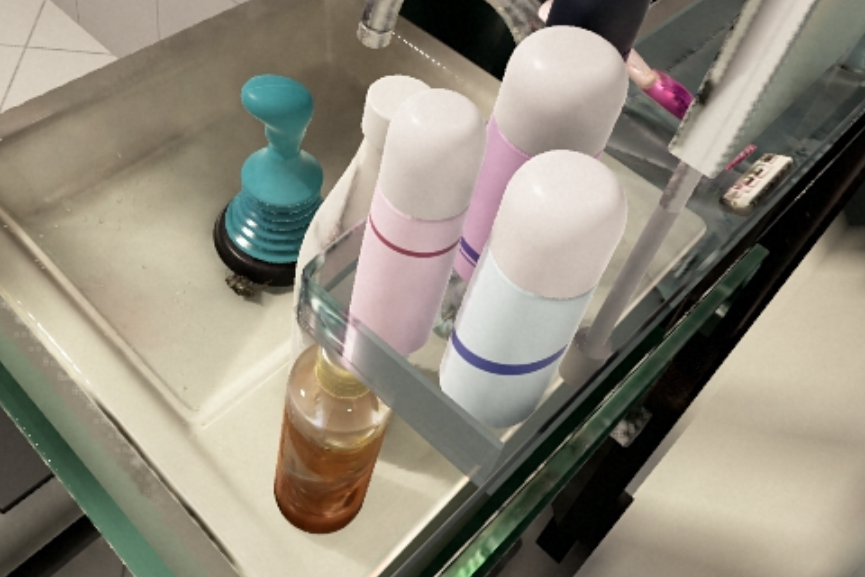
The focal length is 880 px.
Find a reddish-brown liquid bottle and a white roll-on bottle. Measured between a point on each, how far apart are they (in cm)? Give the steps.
Reddish-brown liquid bottle: pixel (312, 469), depth ≈ 39.3 cm
White roll-on bottle: pixel (492, 372), depth ≈ 22.9 cm
Offset in the image plane ≈ 9.7 cm
Depth offset = 39.3 - 22.9 = 16.4 cm
Distance = √(offset in the image plane² + depth offset²) = √(9.7² + 16.4²) = 19.1 cm
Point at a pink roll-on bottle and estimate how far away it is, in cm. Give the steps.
Location: (418, 271)
Edges: (358, 260), (448, 282)
Span in pixels = √((448 - 358)² + (282 - 260)²) = 93 px
Real span ≈ 2.5 cm
Depth = focal length · real span / span in pixels = 880 · 2.5 / 93 = 23.7 cm
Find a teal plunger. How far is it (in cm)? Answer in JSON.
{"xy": [262, 238], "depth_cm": 63.7}
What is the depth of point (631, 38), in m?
0.272
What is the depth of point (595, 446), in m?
0.650
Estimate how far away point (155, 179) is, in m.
0.679
